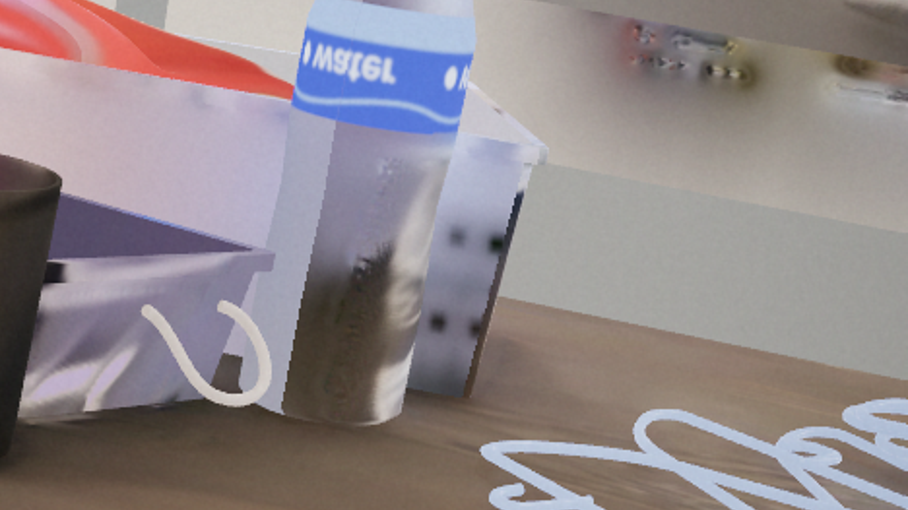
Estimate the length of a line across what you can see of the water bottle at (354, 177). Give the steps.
Real size ~ 6.4 cm
Opposite edges: (283, 164), (440, 194)
Size in pixels = sqrt((440 - 283)**2 + (194 - 164)**2) = 160 px
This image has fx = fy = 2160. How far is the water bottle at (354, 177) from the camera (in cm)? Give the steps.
Distance = focal length * real size / size in pixels = 2160 * 6.4 / 160 = 86.4 cm
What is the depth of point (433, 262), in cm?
92.5
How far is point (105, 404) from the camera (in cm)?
83.1
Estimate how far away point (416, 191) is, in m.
0.85
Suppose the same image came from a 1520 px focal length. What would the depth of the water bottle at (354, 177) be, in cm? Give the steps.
Distance = focal length * real size / size in pixels = 1520 * 6.4 / 160 = 60.8 cm
